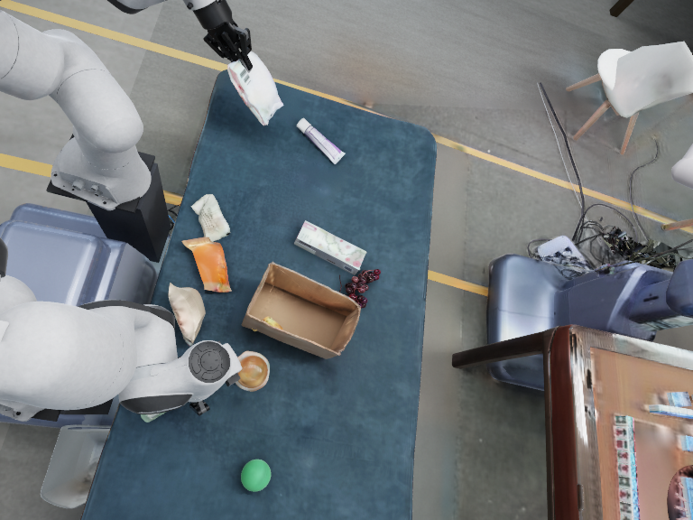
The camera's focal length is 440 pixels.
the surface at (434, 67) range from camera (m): 2.626
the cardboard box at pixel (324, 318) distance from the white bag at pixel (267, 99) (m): 0.584
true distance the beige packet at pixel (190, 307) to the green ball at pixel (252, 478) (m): 0.395
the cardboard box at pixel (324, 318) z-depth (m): 1.159
